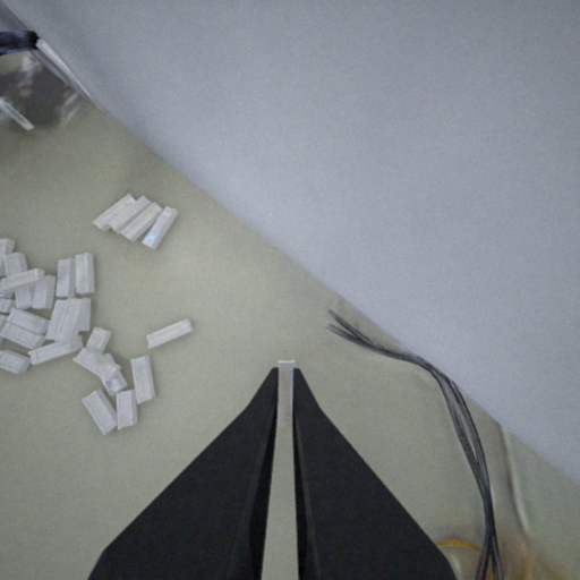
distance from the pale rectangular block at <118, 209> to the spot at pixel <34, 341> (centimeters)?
Best guess: 9.6cm.

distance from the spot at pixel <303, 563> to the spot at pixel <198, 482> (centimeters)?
Best guess: 5.1cm.

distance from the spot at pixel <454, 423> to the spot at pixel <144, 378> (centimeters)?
Best guess: 19.0cm.

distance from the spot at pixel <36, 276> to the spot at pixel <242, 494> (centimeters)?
Best guess: 18.0cm.

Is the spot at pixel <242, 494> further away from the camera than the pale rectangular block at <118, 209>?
No

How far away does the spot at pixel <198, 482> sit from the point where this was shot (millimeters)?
43mm or so.

